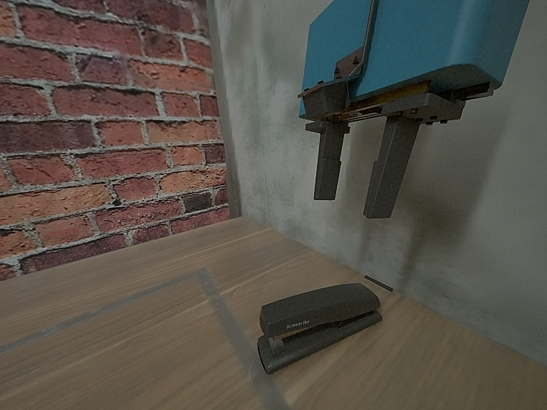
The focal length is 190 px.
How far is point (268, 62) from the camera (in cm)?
42.4
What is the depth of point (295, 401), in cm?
16.9
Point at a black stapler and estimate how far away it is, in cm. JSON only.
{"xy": [318, 327], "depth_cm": 22.6}
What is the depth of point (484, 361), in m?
0.19
